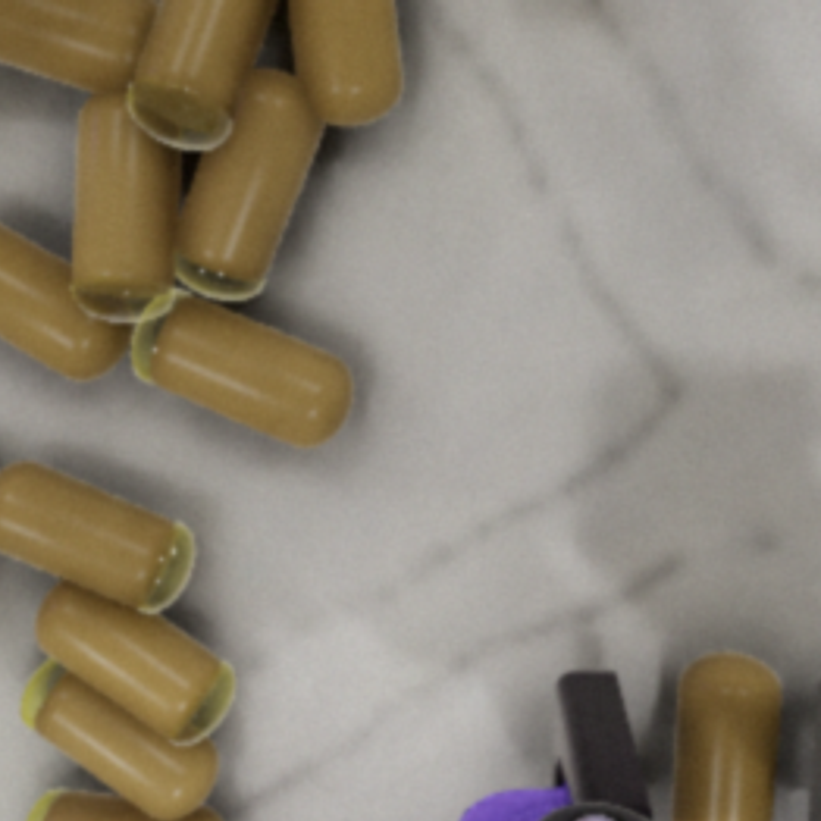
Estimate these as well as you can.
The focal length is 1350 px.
Query: In the left-right direction, how far is the surface at column 183, row 647 from the fingers? I need it in inches.
Result: 2.6 left
Query: Checking alignment with the surface at column 493, row 402: does the arm go left or right?
Result: left
Query: The surface at column 493, row 402 — depth? I need it in inches. Number only.
Result: 6.5
Query: vertical distance from gripper axis to the surface at column 183, row 647 (end-effector frame)? I need it in inches.
Result: 0.4 up
